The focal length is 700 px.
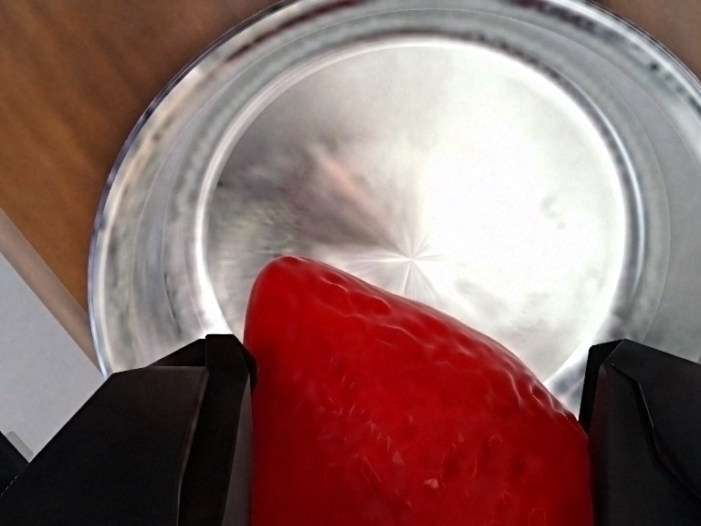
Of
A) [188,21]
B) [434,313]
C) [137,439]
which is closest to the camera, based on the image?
[137,439]

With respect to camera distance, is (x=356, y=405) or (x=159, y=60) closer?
(x=356, y=405)

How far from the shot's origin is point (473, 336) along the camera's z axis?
7.4 cm

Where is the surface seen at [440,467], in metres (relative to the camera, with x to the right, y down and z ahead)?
(0.008, 0.017, 0.060)

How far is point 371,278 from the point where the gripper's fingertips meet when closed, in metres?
0.055

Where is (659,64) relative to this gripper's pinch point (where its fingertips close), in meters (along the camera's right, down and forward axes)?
(0.031, -0.043, 0.011)

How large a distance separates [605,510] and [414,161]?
0.069m

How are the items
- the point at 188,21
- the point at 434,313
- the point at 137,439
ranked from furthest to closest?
the point at 188,21, the point at 434,313, the point at 137,439

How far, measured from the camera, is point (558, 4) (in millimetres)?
84

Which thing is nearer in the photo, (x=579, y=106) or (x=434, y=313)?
(x=434, y=313)

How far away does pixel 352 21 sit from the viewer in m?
0.109

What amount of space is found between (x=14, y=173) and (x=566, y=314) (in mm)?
102

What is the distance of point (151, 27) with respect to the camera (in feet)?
0.372

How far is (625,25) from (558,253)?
0.049m

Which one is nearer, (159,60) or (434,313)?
(434,313)

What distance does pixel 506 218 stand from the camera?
4.87 inches

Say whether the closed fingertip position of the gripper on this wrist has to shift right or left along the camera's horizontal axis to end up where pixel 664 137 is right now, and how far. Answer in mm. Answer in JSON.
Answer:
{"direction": "right", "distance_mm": 39}

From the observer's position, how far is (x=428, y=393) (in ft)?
0.210

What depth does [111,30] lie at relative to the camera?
11.4cm

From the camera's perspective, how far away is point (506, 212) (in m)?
0.123

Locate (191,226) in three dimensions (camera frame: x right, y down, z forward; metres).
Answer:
(-0.028, -0.007, 0.125)

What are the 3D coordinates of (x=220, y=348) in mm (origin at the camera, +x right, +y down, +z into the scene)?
(-12, 8, 67)

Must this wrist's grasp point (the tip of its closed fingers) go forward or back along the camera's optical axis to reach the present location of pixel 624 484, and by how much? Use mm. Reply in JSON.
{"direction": "back", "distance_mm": 16}

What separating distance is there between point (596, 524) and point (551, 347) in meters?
0.069

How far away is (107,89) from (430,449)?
0.283 ft

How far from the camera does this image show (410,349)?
6.8cm
